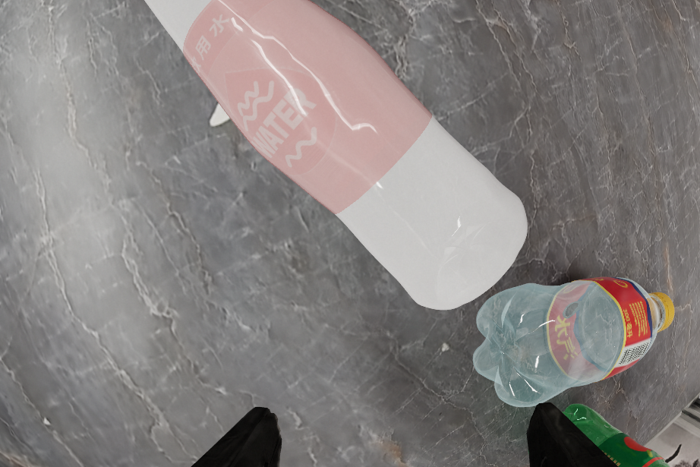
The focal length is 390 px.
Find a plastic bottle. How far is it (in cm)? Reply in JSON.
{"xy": [327, 130], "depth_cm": 11.4}
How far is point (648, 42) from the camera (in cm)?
23.1
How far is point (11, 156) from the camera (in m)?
0.12
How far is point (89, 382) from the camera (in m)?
0.15
